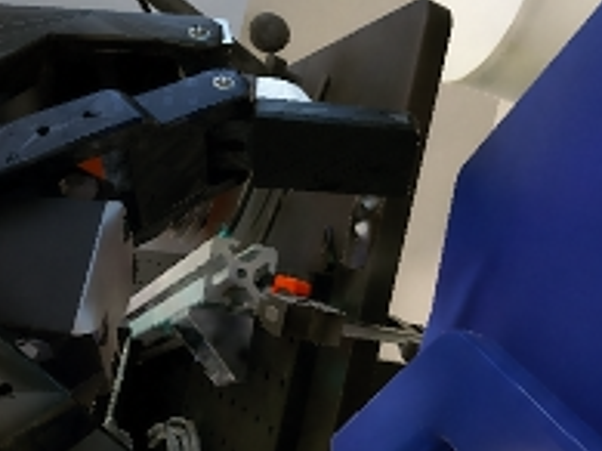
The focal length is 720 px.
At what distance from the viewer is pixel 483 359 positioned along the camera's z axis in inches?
3.72

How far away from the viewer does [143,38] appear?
179mm

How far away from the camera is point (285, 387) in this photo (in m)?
0.397

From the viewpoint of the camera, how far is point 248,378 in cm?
45.6

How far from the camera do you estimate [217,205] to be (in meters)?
0.679

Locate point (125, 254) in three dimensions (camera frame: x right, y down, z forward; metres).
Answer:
(-0.031, 0.006, 0.148)

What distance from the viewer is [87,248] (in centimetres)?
14.0

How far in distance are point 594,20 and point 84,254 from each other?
103 mm

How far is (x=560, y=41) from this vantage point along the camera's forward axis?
1118mm

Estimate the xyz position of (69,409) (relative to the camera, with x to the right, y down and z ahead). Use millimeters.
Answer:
(-31, 26, 110)

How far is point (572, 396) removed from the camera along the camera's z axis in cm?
8.5

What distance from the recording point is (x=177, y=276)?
19.79 inches

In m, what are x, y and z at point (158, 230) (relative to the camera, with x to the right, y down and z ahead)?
(-0.030, 0.002, 0.177)
